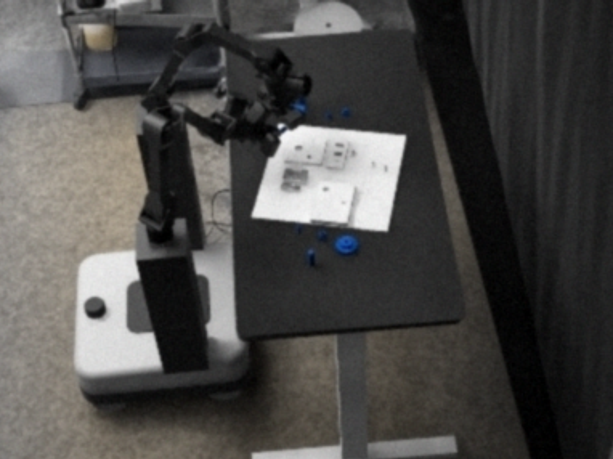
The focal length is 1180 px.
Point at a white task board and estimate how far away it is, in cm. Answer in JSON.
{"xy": [318, 185], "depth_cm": 333.8}
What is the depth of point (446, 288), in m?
3.116
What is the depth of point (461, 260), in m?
4.181
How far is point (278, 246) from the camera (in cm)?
322.9
